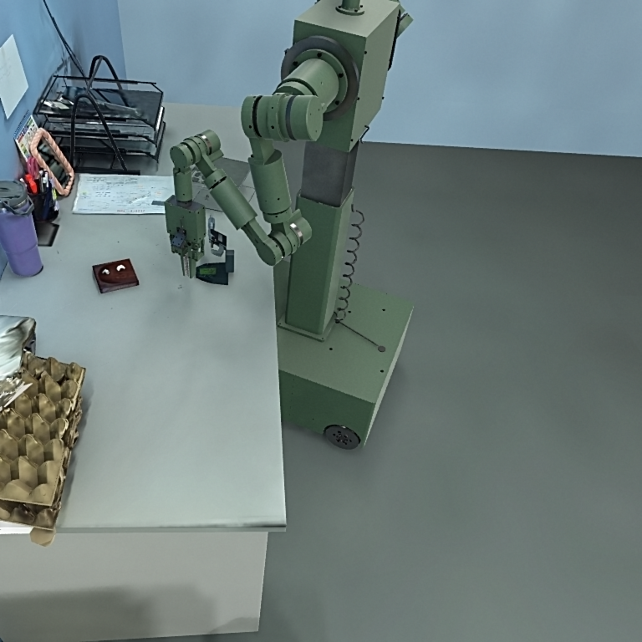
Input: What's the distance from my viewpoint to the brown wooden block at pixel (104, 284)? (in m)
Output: 1.59
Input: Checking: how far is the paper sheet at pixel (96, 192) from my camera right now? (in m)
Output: 1.91
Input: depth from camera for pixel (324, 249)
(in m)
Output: 1.85
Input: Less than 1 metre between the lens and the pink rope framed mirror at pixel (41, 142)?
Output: no
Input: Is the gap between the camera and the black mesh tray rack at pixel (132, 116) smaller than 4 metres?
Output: yes
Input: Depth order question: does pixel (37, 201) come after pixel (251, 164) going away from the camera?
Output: yes
